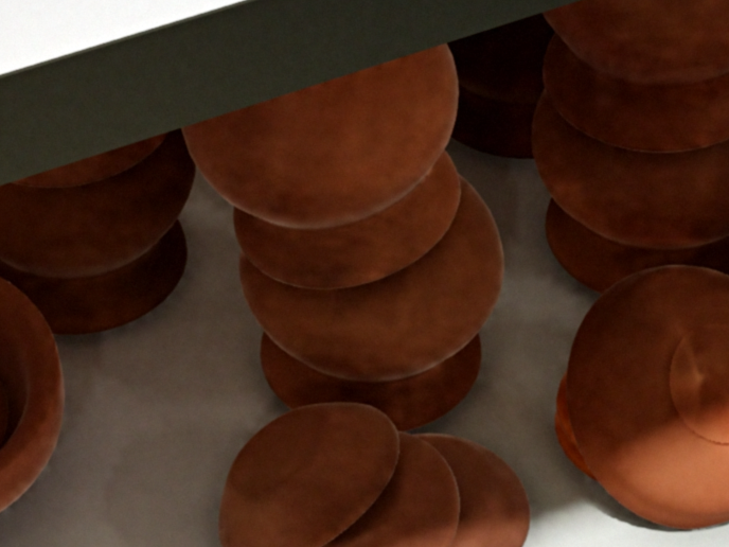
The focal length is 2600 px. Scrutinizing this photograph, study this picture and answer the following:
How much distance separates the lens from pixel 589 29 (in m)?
0.82

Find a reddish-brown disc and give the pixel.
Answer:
(327, 457)

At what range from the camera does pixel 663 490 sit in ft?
2.69

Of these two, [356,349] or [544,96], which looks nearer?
[356,349]

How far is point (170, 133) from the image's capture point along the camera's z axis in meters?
0.87

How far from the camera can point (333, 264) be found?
2.650ft

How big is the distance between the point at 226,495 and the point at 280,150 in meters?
0.12

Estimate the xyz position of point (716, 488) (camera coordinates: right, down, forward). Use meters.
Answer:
(0.111, 0.068, 0.823)

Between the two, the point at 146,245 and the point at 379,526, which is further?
the point at 146,245

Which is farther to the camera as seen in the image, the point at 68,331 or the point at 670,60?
the point at 68,331

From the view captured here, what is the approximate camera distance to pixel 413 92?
2.540 feet

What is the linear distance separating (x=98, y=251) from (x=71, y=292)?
3.2 centimetres

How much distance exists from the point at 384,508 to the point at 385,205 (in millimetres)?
94

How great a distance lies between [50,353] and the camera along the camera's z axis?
0.82m

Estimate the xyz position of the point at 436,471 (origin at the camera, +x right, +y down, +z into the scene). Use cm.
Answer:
(2.2, 6.2, 81.4)

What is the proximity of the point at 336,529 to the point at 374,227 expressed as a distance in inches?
3.70

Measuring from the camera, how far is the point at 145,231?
869mm

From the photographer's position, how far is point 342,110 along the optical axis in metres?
0.76
